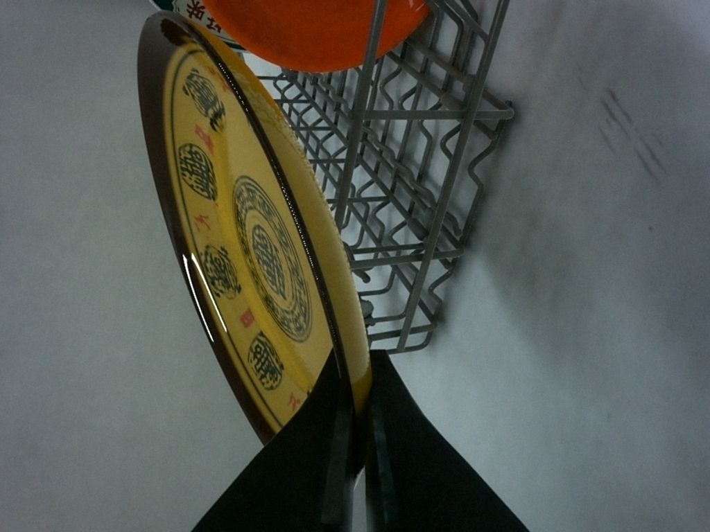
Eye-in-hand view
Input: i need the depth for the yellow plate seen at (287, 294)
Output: 0.188 m
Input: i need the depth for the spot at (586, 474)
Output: 0.275 m
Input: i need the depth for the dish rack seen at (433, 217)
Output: 0.361 m
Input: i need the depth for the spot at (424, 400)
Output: 0.413 m
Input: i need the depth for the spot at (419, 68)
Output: 0.389 m
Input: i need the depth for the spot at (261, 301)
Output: 0.217 m
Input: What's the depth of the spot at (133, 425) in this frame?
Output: 0.494 m
